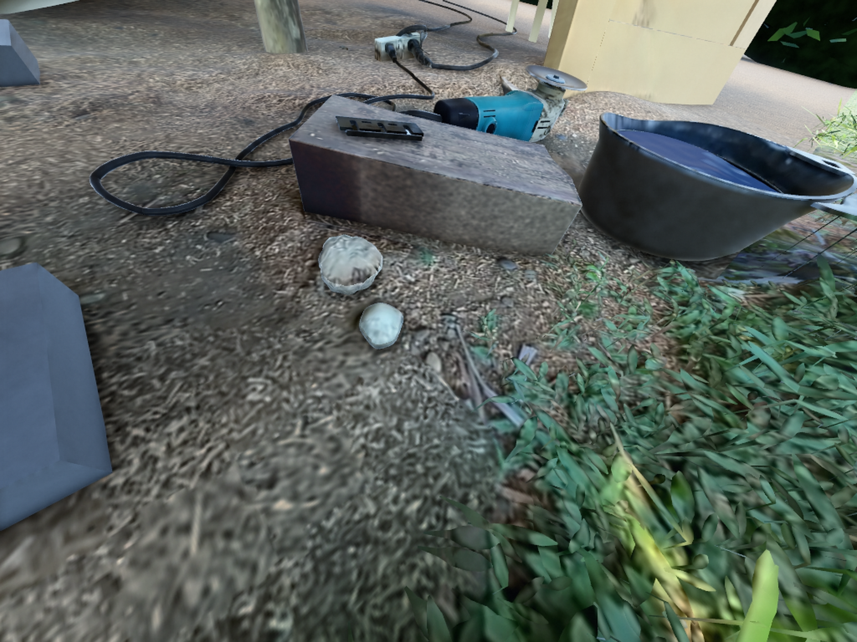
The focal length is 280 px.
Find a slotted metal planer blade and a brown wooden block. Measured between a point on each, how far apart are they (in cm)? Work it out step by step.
Slotted metal planer blade: pixel (382, 127), depth ≈ 27.8 cm
Brown wooden block: pixel (507, 214), depth ≈ 26.7 cm
Offset across the image ≈ 15.3 cm
Depth offset = 27.8 − 26.7 = 1.1 cm
Distance = √(offset across the image² + depth offset²) = √(15.3² + 1.1²) = 15.3 cm
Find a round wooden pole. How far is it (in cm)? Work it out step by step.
Position in the image: (283, 21)
Edges: (260, 29), (302, 21)
Apparent span = √((302 − 260)² + (29 − 21)²) = 43 px
True span ≈ 8.3 cm
Distance = focal length × true span / apparent span = 280 × 8.3 / 43 = 54.0 cm
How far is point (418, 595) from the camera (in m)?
0.121
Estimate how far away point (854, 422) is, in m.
0.178
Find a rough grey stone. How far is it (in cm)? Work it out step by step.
Position in the image: (361, 262)
Edges: (318, 257), (379, 272)
Apparent span = √((379 − 318)² + (272 − 257)²) = 63 px
True span ≈ 5.1 cm
Distance = focal length × true span / apparent span = 280 × 5.1 / 63 = 22.7 cm
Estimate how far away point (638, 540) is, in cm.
12.9
